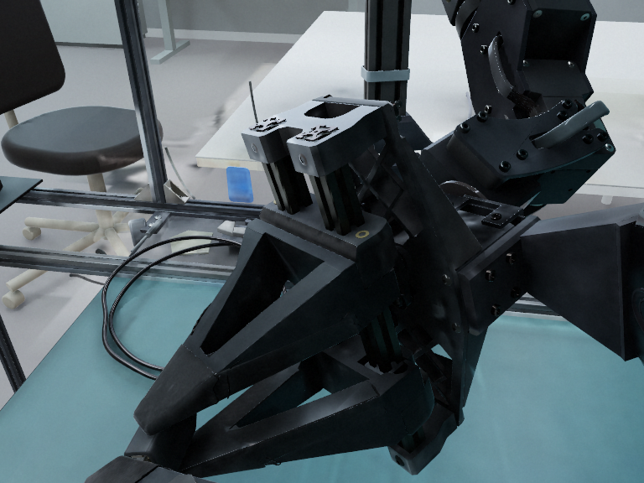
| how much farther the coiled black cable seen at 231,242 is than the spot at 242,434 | 52.2 centimetres. |
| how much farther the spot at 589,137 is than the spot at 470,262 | 5.0 centimetres. |
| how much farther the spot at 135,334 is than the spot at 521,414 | 10.1 centimetres. |
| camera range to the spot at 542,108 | 27.1 centimetres. |
